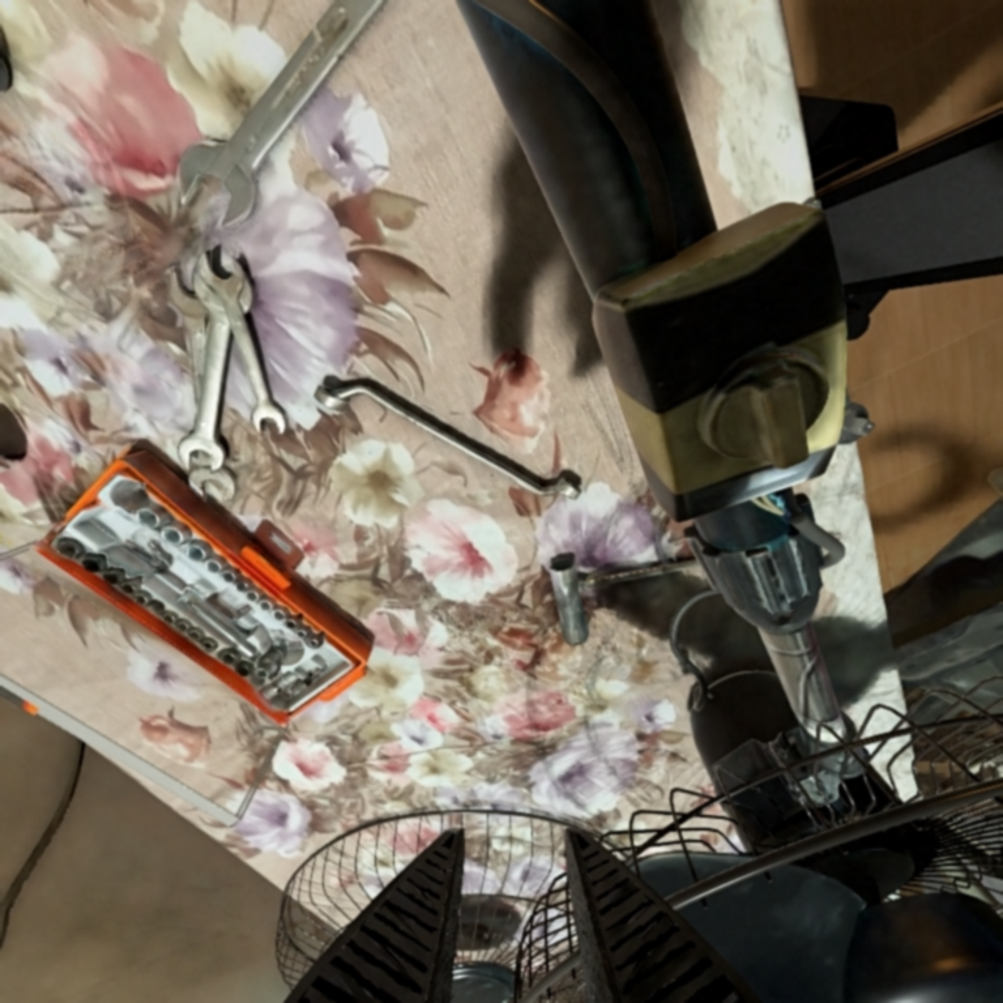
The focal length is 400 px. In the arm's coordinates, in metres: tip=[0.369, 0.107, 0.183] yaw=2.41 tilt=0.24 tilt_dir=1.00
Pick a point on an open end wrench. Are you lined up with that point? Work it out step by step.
Open end wrench: at (213, 372)
Going straight down, the gripper lands at: (494, 510)
Gap right in the picture ≈ -0.197 m
Gap up in the picture ≈ 0.111 m
Picture right, in the arm's axes = (cos(yaw), sin(yaw)) = (cos(2.41), sin(2.41)) = (-0.744, 0.668)
Picture up, in the arm's axes = (-sin(yaw), cos(yaw)) = (-0.668, -0.744)
Move = gap right × picture right + gap up × picture up = -0.197 × (-0.744, 0.668) + 0.111 × (-0.668, -0.744) = (0.072, -0.214) m
Goal = tip + move = (0.369, 0.107) + (0.072, -0.214) = (0.441, -0.107) m
Distance to move = √(0.072² + (-0.214)²) = 0.226 m
Lined up (within 0.02 m)? 0.226 ≥ 0.02, so no
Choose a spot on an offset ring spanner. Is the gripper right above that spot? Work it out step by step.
Offset ring spanner: at (332, 396)
Going straight down, the gripper lands at: (494, 510)
Gap right in the picture ≈ -0.113 m
Gap up in the picture ≈ 0.096 m
Picture right, in the arm's axes = (cos(yaw), sin(yaw)) = (cos(2.41), sin(2.41)) = (-0.744, 0.668)
Picture up, in the arm's axes = (-sin(yaw), cos(yaw)) = (-0.668, -0.744)
Move = gap right × picture right + gap up × picture up = -0.113 × (-0.744, 0.668) + 0.096 × (-0.668, -0.744) = (0.020, -0.147) m
Goal = tip + move = (0.369, 0.107) + (0.020, -0.147) = (0.389, -0.040) m
Distance to move = √(0.020² + (-0.147)²) = 0.148 m
Lined up (within 0.02 m)? 0.148 ≥ 0.02, so no
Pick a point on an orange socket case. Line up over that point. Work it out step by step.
Orange socket case: at (85, 687)
Going straight down, the gripper lands at: (494, 510)
Gap right in the picture ≈ -0.283 m
Gap up in the picture ≈ -0.090 m
Picture right, in the arm's axes = (cos(yaw), sin(yaw)) = (cos(2.41), sin(2.41)) = (-0.744, 0.668)
Picture up, in the arm's axes = (-sin(yaw), cos(yaw)) = (-0.668, -0.744)
Move = gap right × picture right + gap up × picture up = -0.283 × (-0.744, 0.668) + (-0.090) × (-0.668, -0.744) = (0.271, -0.122) m
Goal = tip + move = (0.369, 0.107) + (0.271, -0.122) = (0.640, -0.015) m
Distance to move = √(0.271² + (-0.122)²) = 0.297 m
Lined up to begin with (within 0.02 m)? 0.297 ≥ 0.02, so no
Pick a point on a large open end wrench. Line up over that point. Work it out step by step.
Large open end wrench: at (278, 107)
Going straight down, the gripper lands at: (494, 510)
Gap right in the picture ≈ -0.125 m
Gap up in the picture ≈ 0.257 m
Picture right, in the arm's axes = (cos(yaw), sin(yaw)) = (cos(2.41), sin(2.41)) = (-0.744, 0.668)
Picture up, in the arm's axes = (-sin(yaw), cos(yaw)) = (-0.668, -0.744)
Move = gap right × picture right + gap up × picture up = -0.125 × (-0.744, 0.668) + 0.257 × (-0.668, -0.744) = (-0.079, -0.275) m
Goal = tip + move = (0.369, 0.107) + (-0.079, -0.275) = (0.290, -0.168) m
Distance to move = √((-0.079)² + (-0.275)²) = 0.286 m
Lined up to begin with (within 0.02 m)? 0.286 ≥ 0.02, so no
